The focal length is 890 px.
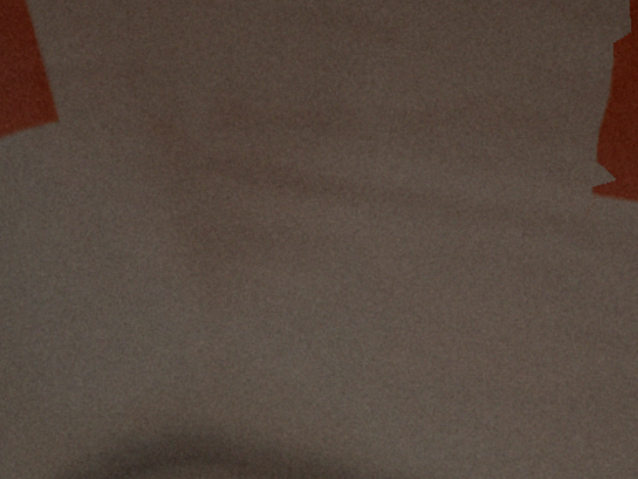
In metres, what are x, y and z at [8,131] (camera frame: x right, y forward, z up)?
(-0.079, 0.234, 0.028)

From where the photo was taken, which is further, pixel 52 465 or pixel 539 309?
pixel 52 465

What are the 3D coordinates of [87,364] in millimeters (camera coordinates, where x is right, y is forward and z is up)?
(-73, 287, -40)

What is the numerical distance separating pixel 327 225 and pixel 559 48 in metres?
0.081

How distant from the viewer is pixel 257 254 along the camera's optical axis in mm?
255

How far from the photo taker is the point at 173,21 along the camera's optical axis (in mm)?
217

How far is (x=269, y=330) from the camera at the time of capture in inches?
10.75

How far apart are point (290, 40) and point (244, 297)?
0.293 ft

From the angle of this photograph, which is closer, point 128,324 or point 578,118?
point 578,118

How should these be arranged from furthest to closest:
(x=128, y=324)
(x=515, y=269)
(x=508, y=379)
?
(x=128, y=324) > (x=508, y=379) > (x=515, y=269)

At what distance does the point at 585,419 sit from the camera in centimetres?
24.8

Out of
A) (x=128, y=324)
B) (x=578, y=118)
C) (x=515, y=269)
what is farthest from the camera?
(x=128, y=324)

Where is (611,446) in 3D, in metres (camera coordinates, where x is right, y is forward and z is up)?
(0.084, 0.251, -0.060)

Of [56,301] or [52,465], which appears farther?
[52,465]

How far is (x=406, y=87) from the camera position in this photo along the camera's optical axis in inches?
7.98

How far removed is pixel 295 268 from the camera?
253 millimetres

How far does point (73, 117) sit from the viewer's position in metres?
0.238

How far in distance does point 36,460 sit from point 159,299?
2.63 inches

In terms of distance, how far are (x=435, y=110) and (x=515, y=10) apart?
0.103 ft

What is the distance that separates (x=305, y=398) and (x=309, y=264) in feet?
0.189

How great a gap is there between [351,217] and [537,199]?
0.162 ft

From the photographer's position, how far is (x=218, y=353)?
28.9 cm

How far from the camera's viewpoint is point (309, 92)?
0.214 metres
